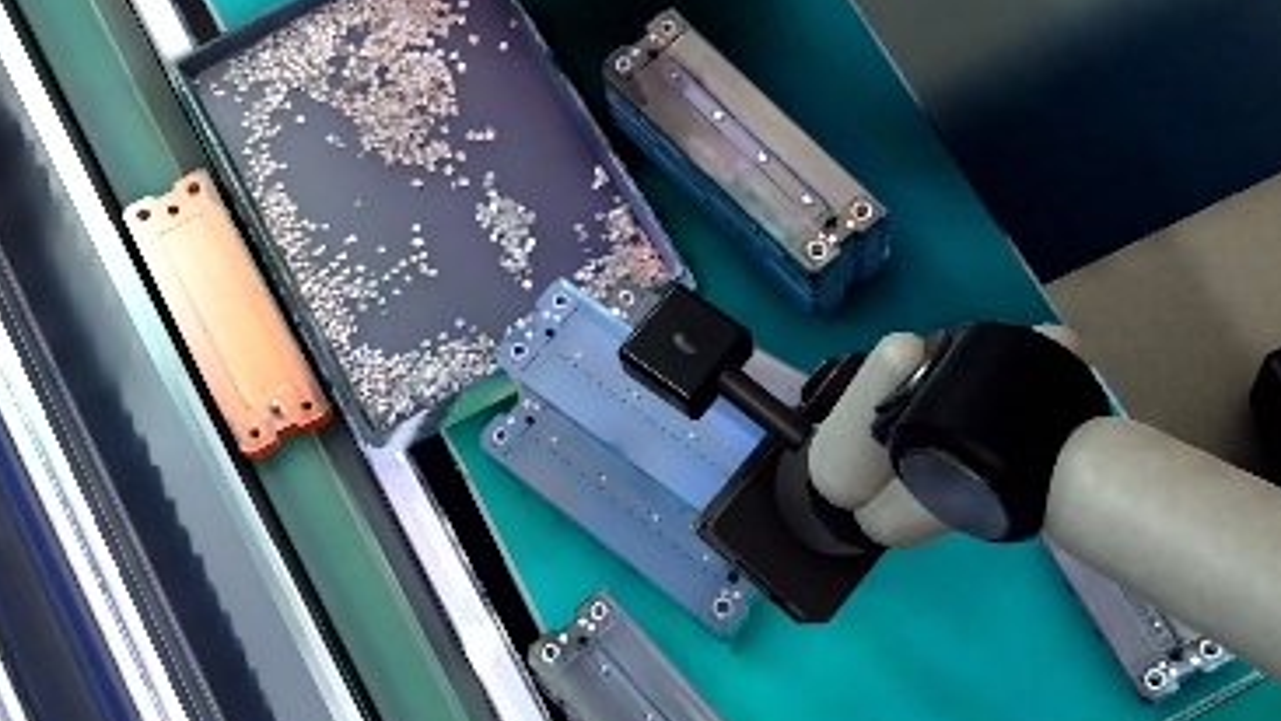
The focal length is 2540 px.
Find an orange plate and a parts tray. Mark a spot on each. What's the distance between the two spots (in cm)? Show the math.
Orange plate: at (271, 400), depth ~ 136.4 cm
Parts tray: at (544, 113), depth ~ 140.6 cm
Difference in the image plane ~ 21.6 cm
Depth difference = 140.6 - 136.4 = 4.2 cm
Distance = sqrt(difference in the image plane**2 + depth difference**2) = sqrt(21.6**2 + 4.2**2) = 22.0 cm
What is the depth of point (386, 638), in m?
1.325
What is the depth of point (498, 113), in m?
1.409
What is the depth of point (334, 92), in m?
1.423
